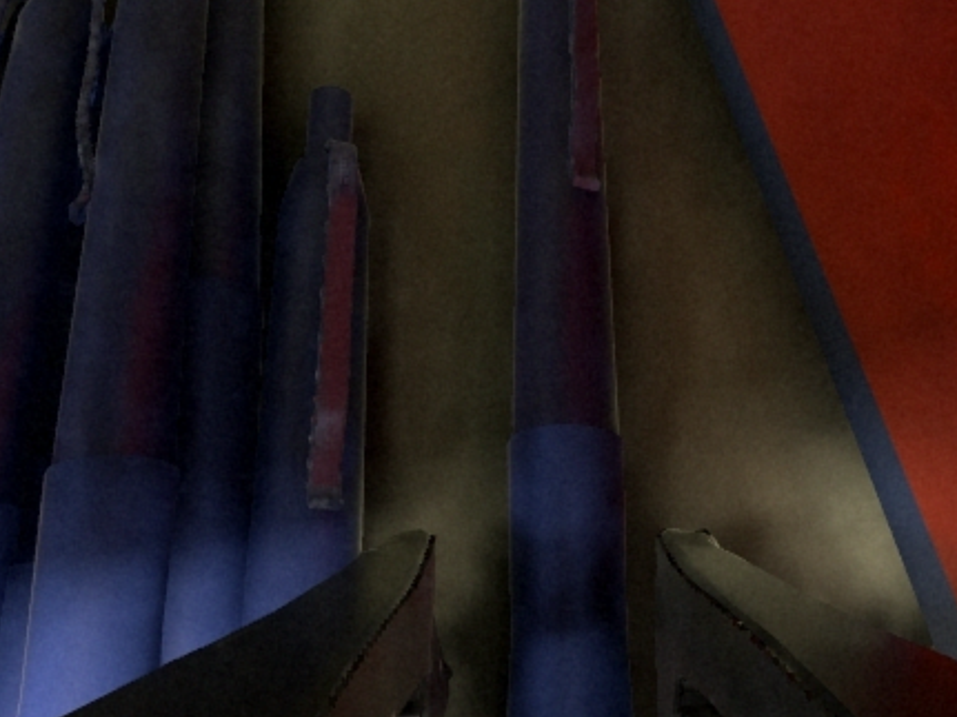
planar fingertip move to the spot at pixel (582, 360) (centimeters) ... right by 0.4, then up by 1.8
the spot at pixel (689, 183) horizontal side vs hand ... right
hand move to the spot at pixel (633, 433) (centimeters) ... right by 1.1, then up by 0.7, then forward by 2.0
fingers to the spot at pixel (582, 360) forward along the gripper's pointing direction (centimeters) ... 1.5
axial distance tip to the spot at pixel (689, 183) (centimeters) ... 4.4
